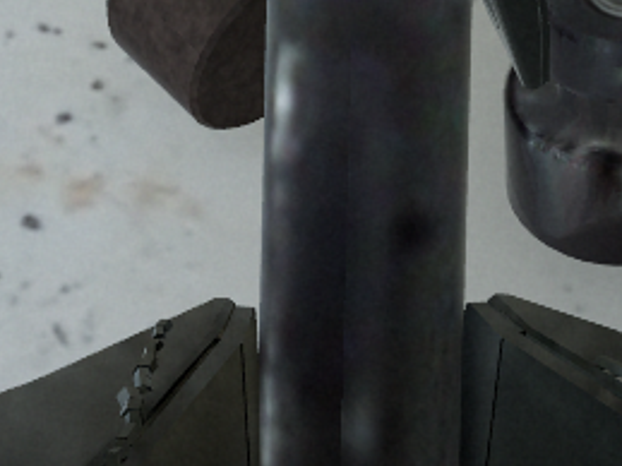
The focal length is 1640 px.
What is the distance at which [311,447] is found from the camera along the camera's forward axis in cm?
9.3

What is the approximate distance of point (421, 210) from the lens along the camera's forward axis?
92 mm

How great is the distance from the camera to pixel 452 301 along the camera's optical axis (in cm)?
9.5

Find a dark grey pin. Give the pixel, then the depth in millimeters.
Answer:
[373,51], 91 millimeters

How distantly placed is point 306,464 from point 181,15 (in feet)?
0.593

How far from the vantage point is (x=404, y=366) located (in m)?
0.093

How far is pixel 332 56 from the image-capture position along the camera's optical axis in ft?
0.298

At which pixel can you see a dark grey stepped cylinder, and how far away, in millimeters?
(615, 162), 249 millimeters

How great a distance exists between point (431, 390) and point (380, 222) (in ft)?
0.033

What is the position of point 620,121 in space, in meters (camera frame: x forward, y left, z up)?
(0.252, -0.048, 0.017)

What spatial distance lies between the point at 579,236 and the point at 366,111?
0.581 feet

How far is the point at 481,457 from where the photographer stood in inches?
3.28

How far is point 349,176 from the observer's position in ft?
0.299

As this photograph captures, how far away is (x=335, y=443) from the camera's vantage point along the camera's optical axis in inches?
3.65

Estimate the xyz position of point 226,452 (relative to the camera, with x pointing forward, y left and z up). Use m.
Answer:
(0.070, 0.004, -0.009)
